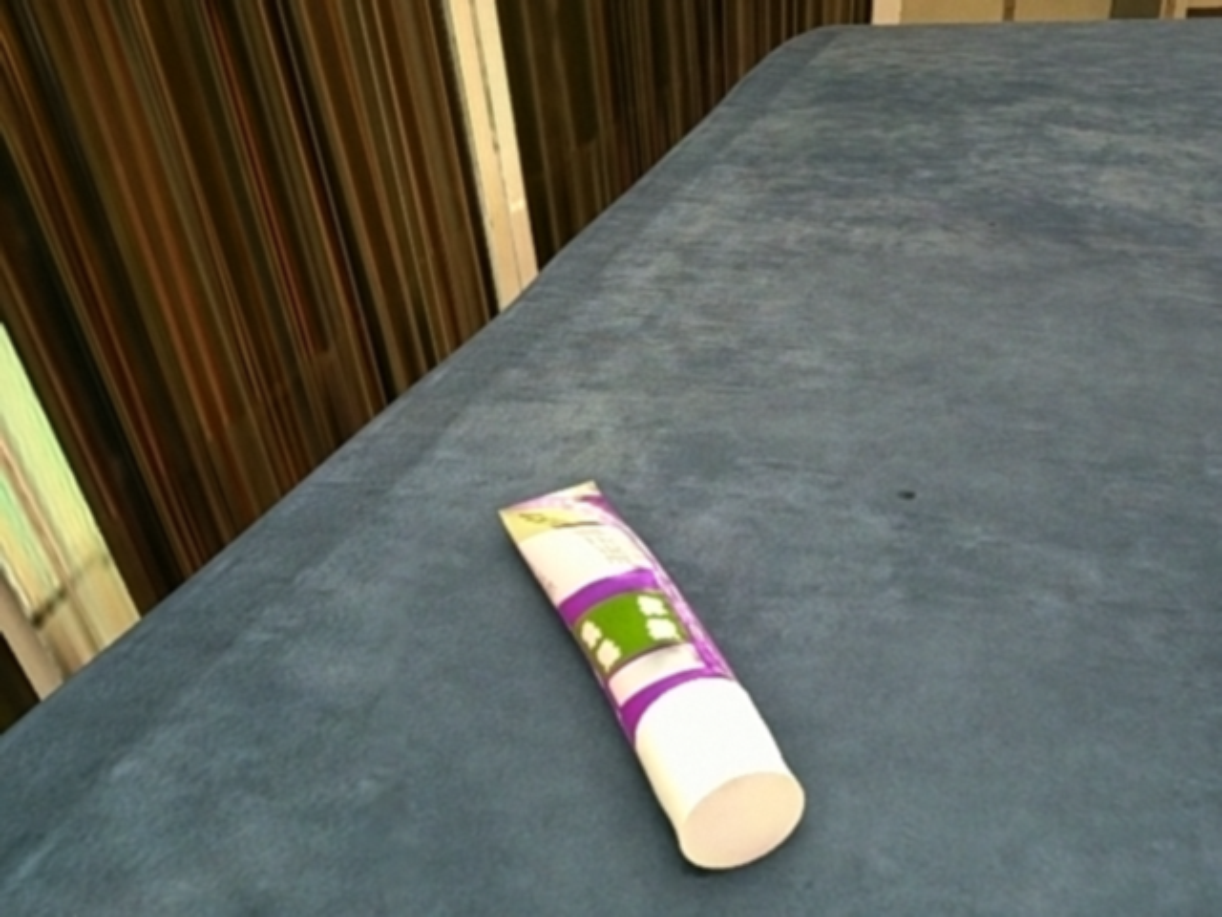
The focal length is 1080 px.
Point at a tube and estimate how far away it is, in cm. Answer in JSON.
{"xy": [632, 597], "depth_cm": 30.4}
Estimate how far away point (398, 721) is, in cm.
31.5
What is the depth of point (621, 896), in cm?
26.0
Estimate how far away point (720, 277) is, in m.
0.548
